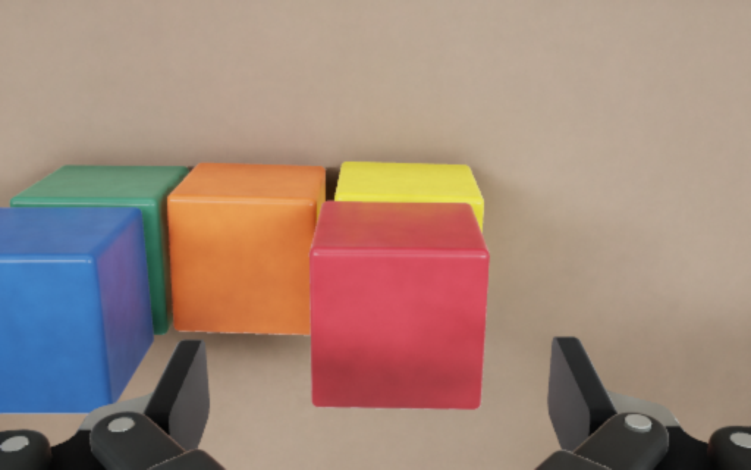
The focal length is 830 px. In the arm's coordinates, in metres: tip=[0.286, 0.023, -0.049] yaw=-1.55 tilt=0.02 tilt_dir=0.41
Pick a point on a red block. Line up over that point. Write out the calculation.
Red block: pixel (379, 306)
Spot straight below the gripper: (378, 327)
Error right in the picture ≈ 0.000 m
Error up in the picture ≈ 0.006 m
Picture right, in the arm's axes = (cos(yaw), sin(yaw)) = (cos(-1.55), sin(-1.55)) = (0.021, -1.000)
Picture up, in the arm's axes = (-sin(yaw), cos(yaw)) = (1.000, 0.021)
Move = error right × picture right + error up × picture up = 0.000 × (0.021, -1.000) + 0.006 × (1.000, 0.021) = (0.006, 0.000) m
Goal = tip + move = (0.286, 0.023) + (0.006, 0.000) = (0.292, 0.023) m
Distance to move = √(0.006² + 0.000²) = 0.006 m
Lined up before moving (within 0.02 m)? 0.006 < 0.02, so yes
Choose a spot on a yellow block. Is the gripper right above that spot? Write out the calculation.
Yellow block: pixel (411, 184)
Spot straight below the gripper: (378, 327)
Error right in the picture ≈ 0.010 m
Error up in the picture ≈ 0.024 m
Picture right, in the arm's axes = (cos(yaw), sin(yaw)) = (cos(-1.55), sin(-1.55)) = (0.021, -1.000)
Picture up, in the arm's axes = (-sin(yaw), cos(yaw)) = (1.000, 0.021)
Move = error right × picture right + error up × picture up = 0.010 × (0.021, -1.000) + 0.024 × (1.000, 0.021) = (0.024, -0.009) m
Goal = tip + move = (0.286, 0.023) + (0.024, -0.009) = (0.310, 0.014) m
Distance to move = √(0.024² + (-0.009)²) = 0.026 m
Lined up (within 0.02 m)? 0.026 ≥ 0.02, so no
